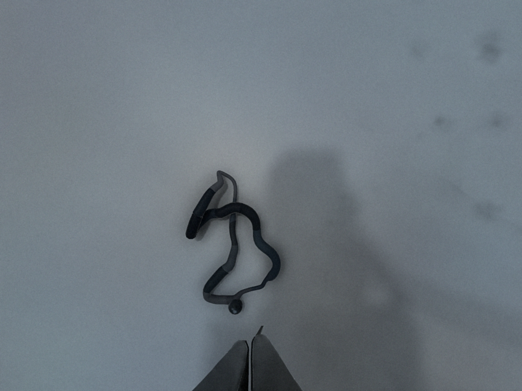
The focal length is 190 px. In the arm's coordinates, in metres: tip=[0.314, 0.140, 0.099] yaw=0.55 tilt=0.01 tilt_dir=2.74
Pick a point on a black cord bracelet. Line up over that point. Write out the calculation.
Black cord bracelet: at (197, 216)
Going straight down, the gripper lands at: (255, 289)
Error right in the picture ≈ -0.030 m
Error up in the picture ≈ 0.043 m
Picture right, in the arm's axes = (cos(yaw), sin(yaw)) = (cos(0.55), sin(0.55)) = (0.853, 0.523)
Picture up, in the arm's axes = (-sin(yaw), cos(yaw)) = (-0.523, 0.853)
Move = error right * picture right + error up * picture up = -0.030 * (0.853, 0.523) + 0.043 * (-0.523, 0.853) = (-0.048, 0.021) m
Goal = tip + move = (0.314, 0.140) + (-0.048, 0.021) = (0.266, 0.161) m
Distance to move = sqrt((-0.048)^2 + 0.021^2) = 0.052 m
Already lined up (within 0.02 m)? 0.052 >= 0.02, so no
